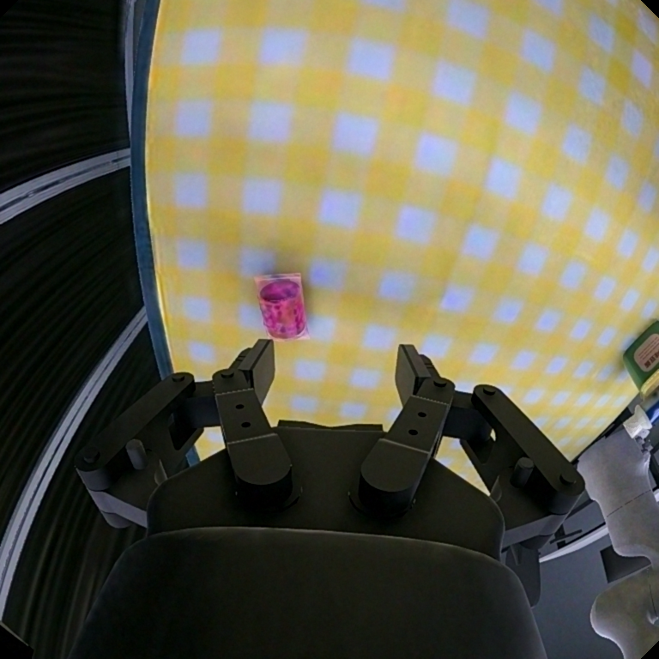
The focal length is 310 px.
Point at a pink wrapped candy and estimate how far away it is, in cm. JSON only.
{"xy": [287, 315], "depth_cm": 22.5}
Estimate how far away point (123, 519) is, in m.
0.065
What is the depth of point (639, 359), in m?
0.247
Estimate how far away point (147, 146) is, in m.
0.173
